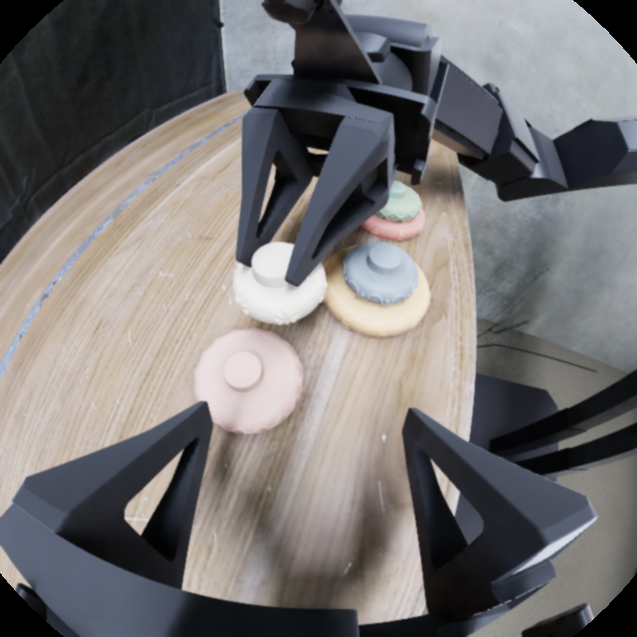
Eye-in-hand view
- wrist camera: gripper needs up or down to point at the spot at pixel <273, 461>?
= down
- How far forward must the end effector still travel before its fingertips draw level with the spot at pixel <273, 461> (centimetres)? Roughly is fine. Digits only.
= 3
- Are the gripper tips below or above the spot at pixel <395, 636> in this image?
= above
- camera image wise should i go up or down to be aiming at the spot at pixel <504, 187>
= up
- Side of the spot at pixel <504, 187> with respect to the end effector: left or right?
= right
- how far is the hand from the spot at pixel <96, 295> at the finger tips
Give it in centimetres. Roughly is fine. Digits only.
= 27
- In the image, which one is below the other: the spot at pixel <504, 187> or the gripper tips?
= the gripper tips
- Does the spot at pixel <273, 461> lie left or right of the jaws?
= left
